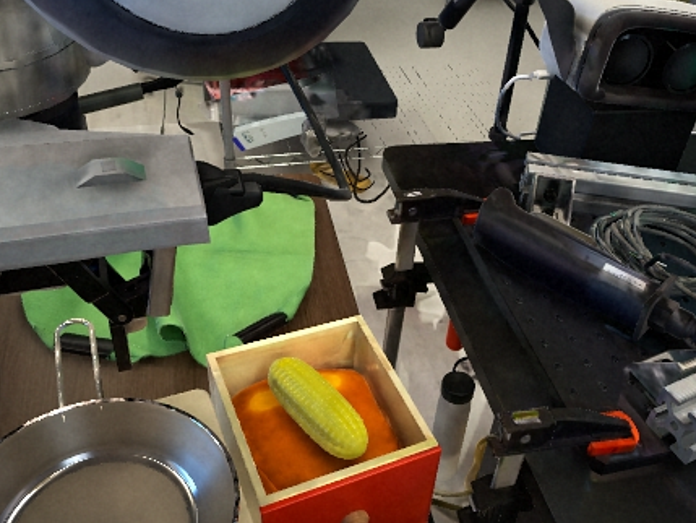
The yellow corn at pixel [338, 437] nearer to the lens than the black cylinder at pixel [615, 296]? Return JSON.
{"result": true}

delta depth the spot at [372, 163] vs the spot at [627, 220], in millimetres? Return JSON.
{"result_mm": 1549}

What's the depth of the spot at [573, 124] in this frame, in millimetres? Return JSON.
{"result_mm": 729}

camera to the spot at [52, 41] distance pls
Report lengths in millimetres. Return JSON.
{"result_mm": 271}

